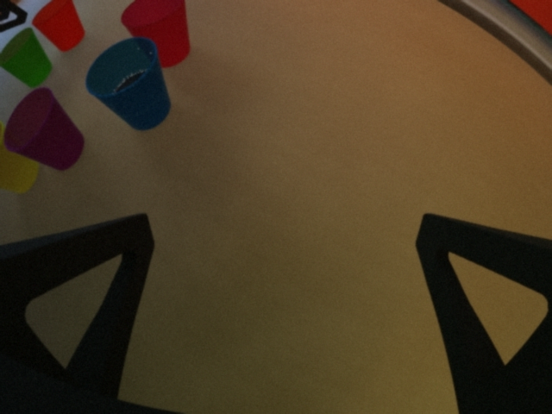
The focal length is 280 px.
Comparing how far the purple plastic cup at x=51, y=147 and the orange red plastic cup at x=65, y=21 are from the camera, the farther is the orange red plastic cup.
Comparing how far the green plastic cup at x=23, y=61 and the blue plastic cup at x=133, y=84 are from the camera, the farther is the green plastic cup.
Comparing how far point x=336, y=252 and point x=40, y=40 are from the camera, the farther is point x=40, y=40.
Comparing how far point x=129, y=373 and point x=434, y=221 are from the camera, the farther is point x=129, y=373.
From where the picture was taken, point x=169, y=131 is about 0.28m away.
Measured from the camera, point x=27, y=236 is 0.24m away.
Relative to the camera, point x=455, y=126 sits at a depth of 0.29m.
